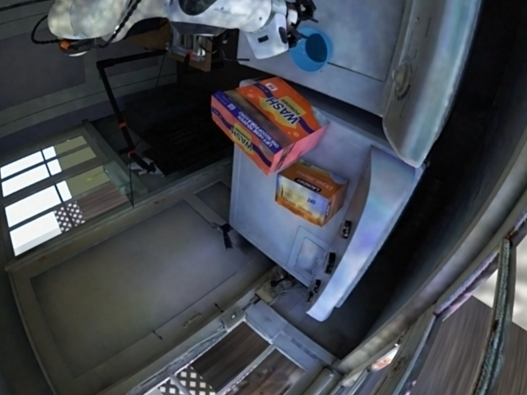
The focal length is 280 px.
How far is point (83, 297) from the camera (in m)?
1.06
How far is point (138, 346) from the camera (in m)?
0.93
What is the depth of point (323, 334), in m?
1.07
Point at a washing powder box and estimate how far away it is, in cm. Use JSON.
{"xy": [251, 125], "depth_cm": 64.6}
